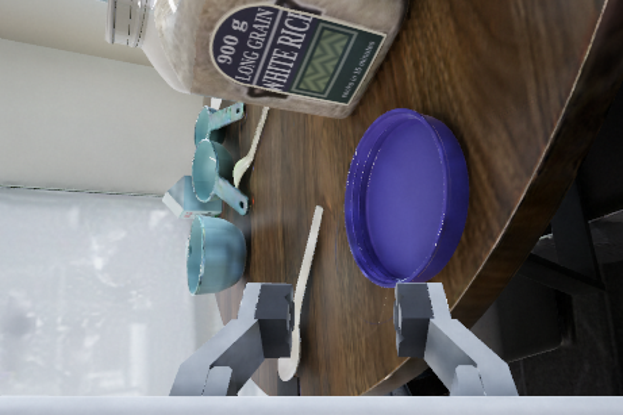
Input: Give the along-axis distance from the fingertip plane to the wooden spoon @ 287,368. [centimetres] Round it. Use a full sentence.
Output: In the gripper's forward direction, the gap from the tips to the wooden spoon @ 287,368 measures 13cm.
Input: Along the gripper's axis, how far is the purple lid @ 422,157 ahead of the jaws? [centimetres] Round it. Use a full sentence.
Output: Counting only the direction the gripper points, the purple lid @ 422,157 is ahead of the jaw tips by 10cm.
Input: how far sideways is pixel 519,160 from the tool tip
[centimetres] Round it. Use a full sentence.
Output: To be in line with pixel 519,160, the fingertips should slide 7cm to the right.
Input: Sideways, where's the wooden spoon @ 287,368 compared to the fingertips? [centimetres] Round it. Use a full sentence.
Output: The sideways correction needed to align the end effector with the wooden spoon @ 287,368 is 5cm to the left.
Input: After a 40cm push forward along its pointing axis, is the end effector still shy of the large teal measuring cup @ 212,273? Yes or no?
Output: no
Input: From the wrist camera view, how far is the fork from the fingertips? [centimetres] Round it. Tell me briefly.
Output: The separation between the fingertips and the fork measures 40cm.
Input: If the end effector travels 20cm straight along where it's pointed, does it stop short of pixel 418,54? Yes or no?
Output: no
Input: For the large teal measuring cup @ 212,273, what's the left/right correction for the gripper? [centimetres] Round it. Use a full sentence.
Output: The off-center distance of the large teal measuring cup @ 212,273 from the gripper centerline is 14cm to the left.
